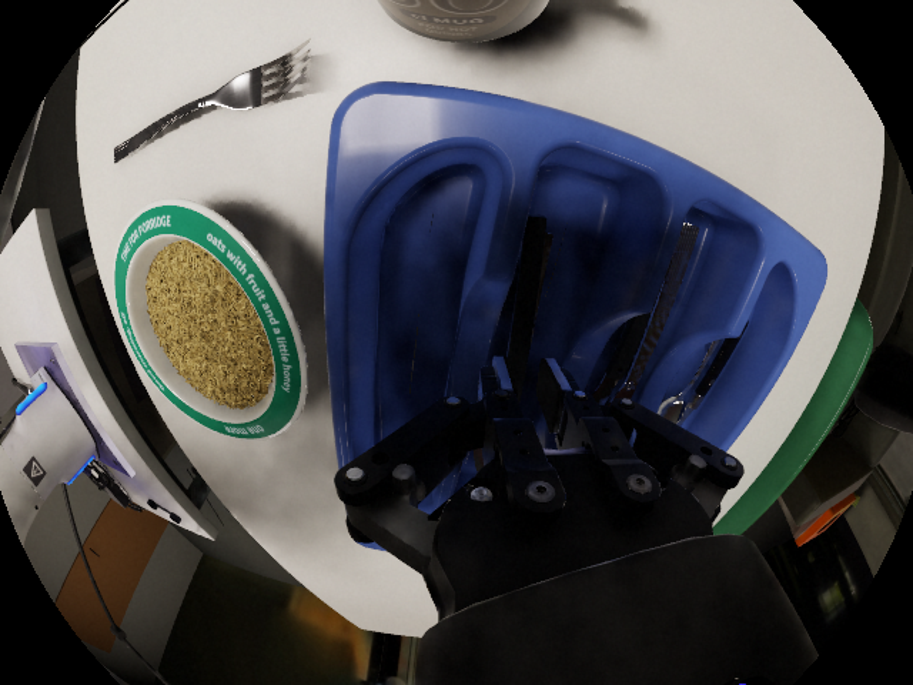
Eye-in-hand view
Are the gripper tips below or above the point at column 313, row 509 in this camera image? above
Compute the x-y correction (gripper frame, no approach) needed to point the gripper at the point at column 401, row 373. left: 7.0 cm / down: 1.8 cm
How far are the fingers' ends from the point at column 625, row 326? 7.5 cm
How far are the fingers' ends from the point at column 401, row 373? 8.1 cm
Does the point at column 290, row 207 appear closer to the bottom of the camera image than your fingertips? no
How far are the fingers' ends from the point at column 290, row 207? 15.7 cm
